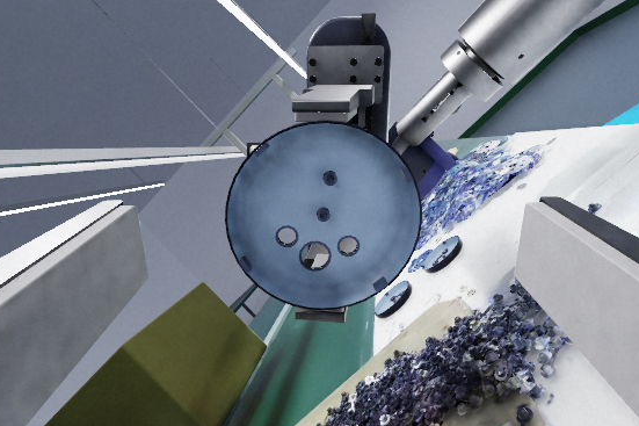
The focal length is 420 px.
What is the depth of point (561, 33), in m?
0.34
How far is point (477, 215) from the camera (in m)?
0.61
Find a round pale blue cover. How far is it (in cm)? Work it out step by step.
Position in the image: (385, 304)
Edge pixels: (377, 316), (410, 283)
Size in the image = √((410 − 377)² + (316 − 283)²) = 47 px
Physical size ≈ 6.3 cm
Depth = focal length × physical size ÷ size in the image = 420 × 6.3 ÷ 47 = 56.3 cm
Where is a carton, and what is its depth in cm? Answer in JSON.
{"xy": [131, 402], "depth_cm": 64.1}
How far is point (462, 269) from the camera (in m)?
0.49
